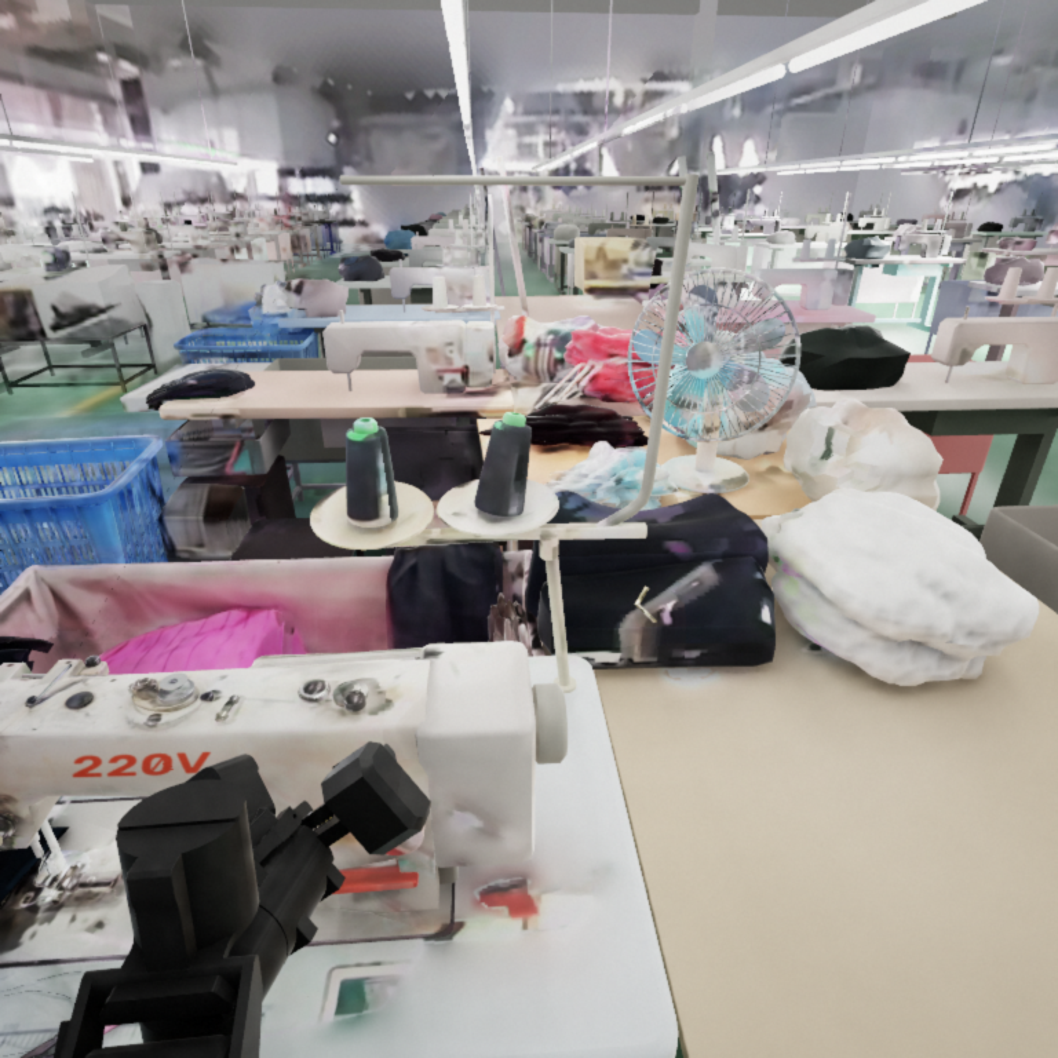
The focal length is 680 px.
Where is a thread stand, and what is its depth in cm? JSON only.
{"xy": [334, 509], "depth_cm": 82.8}
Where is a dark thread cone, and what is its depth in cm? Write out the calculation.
Pixel: (499, 460)
Edges: (496, 514), (519, 413)
Size in the image = √((519 − 496)² + (514 − 413)²) = 104 px
True size ≈ 12.0 cm
Depth = focal length × true size ÷ size in the image = 680 × 12.0 ÷ 104 = 78.5 cm
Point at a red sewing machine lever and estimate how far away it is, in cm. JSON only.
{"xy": [374, 880], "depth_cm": 58.5}
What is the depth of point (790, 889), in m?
0.73
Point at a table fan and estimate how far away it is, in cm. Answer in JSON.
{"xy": [711, 351], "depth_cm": 142.3}
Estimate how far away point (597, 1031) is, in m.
0.56
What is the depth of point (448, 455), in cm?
235.7
